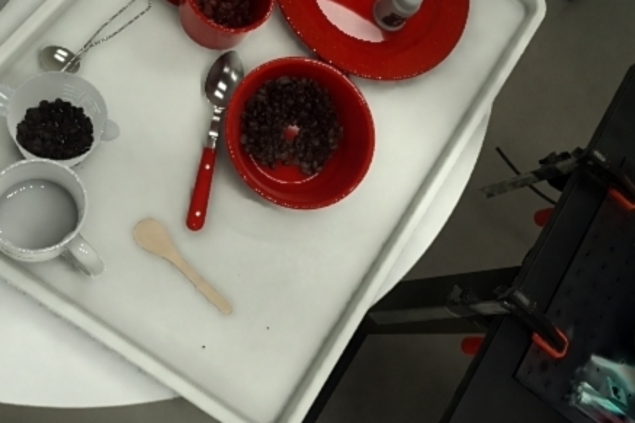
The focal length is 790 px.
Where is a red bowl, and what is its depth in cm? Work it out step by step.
Location: (342, 179)
Endpoints: (300, 57), (300, 208)
Apparent span = 208 - 57 = 151 px
Physical span ≈ 16.2 cm
Depth = focal length · physical span / apparent span = 790 · 16.2 / 151 = 84.8 cm
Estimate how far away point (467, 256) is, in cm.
175.7
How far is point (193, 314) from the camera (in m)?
0.785
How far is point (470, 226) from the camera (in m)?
1.778
